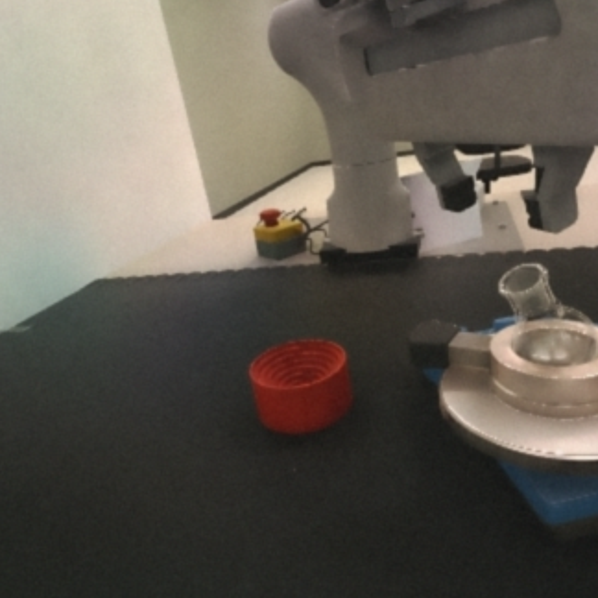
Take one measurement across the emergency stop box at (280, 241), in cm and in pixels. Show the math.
Real size ≈ 10.2 cm
Opposite edges: (273, 208), (284, 260)
Size in pixels = sqrt((284 - 273)^2 + (260 - 208)^2) = 53 px
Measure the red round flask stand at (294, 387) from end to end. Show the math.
Real size ≈ 9.0 cm
Opposite edges: (255, 396), (348, 377)
Size in pixels = sqrt((348 - 255)^2 + (396 - 377)^2) = 95 px
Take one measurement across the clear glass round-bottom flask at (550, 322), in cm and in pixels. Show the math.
Real size ≈ 6.0 cm
Opposite edges: (538, 263), (560, 366)
Size in pixels = sqrt((560 - 538)^2 + (366 - 263)^2) = 105 px
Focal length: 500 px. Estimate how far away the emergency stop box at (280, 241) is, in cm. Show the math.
Depth = focal length * real size / size in pixels = 500 * 10.2 / 53 = 96.2 cm
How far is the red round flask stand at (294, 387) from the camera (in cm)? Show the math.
Depth = focal length * real size / size in pixels = 500 * 9.0 / 95 = 47.4 cm
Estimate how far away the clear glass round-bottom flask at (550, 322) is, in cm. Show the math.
Depth = focal length * real size / size in pixels = 500 * 6.0 / 105 = 28.6 cm
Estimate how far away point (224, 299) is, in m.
0.829
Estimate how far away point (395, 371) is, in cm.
54.0
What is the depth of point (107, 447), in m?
0.485
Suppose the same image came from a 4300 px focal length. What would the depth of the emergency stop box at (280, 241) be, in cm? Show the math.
Depth = focal length * real size / size in pixels = 4300 * 10.2 / 53 = 827.5 cm
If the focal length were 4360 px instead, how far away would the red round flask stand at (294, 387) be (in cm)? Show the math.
Depth = focal length * real size / size in pixels = 4360 * 9.0 / 95 = 413.1 cm
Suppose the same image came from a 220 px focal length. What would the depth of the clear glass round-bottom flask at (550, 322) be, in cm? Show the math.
Depth = focal length * real size / size in pixels = 220 * 6.0 / 105 = 12.6 cm
